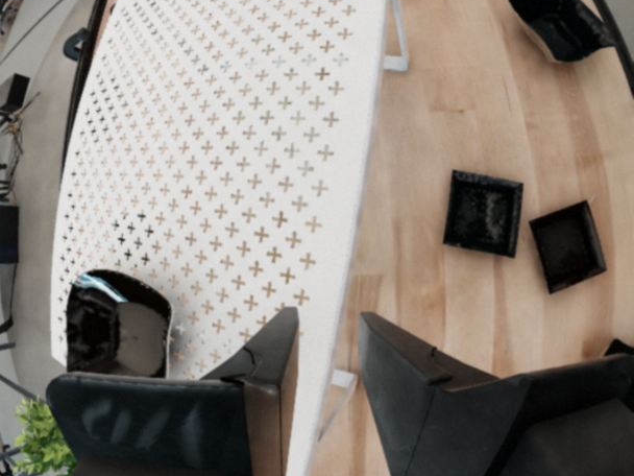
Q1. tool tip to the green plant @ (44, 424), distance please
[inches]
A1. 16.0 in

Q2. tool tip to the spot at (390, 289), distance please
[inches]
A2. 7.4 in

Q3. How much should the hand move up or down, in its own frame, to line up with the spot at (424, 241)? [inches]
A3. down: 0.7 in

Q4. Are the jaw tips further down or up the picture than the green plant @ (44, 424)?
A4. up

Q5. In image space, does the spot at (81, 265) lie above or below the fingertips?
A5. above

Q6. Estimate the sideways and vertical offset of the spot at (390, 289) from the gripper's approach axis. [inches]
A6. right: 2.8 in; down: 2.3 in

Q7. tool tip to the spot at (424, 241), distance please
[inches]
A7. 7.7 in

